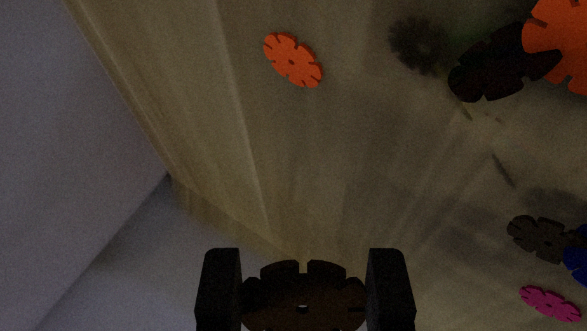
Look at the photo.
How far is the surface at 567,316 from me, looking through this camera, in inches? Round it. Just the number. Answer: 10
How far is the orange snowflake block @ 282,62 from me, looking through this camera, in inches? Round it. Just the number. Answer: 9
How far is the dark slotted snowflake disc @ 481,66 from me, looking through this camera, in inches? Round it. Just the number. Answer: 5
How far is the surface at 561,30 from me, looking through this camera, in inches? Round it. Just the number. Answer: 4
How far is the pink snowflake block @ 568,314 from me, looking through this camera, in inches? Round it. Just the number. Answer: 10
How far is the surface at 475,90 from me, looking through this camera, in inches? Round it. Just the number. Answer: 5
